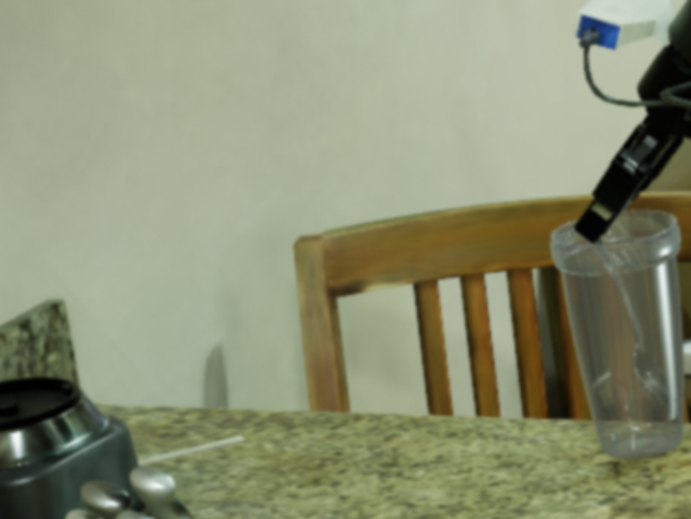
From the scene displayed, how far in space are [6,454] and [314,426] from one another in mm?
354

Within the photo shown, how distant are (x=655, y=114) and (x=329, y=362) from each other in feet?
2.438

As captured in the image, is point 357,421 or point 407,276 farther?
point 407,276

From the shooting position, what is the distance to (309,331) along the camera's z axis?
10.758ft

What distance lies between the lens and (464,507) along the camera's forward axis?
2.669 meters

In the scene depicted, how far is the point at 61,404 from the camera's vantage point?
2701 millimetres

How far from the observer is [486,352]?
10.781 feet

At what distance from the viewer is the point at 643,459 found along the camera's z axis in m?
2.716

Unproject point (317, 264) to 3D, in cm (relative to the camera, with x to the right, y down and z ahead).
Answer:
(-2.7, 0.5, 327.4)

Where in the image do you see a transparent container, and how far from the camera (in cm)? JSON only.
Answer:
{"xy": [636, 375], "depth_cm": 268.2}

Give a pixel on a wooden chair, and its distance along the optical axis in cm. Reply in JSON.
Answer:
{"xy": [438, 238], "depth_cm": 327.2}

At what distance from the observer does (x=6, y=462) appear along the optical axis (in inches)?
105.03

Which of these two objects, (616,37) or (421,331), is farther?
(421,331)

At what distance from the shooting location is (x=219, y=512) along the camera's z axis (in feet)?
9.007

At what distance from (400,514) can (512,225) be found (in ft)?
2.100

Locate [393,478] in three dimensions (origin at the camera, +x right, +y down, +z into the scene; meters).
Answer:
(0.039, 0.179, 2.763)

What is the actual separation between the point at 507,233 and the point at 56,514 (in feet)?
2.432

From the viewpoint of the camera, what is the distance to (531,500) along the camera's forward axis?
8.730 ft
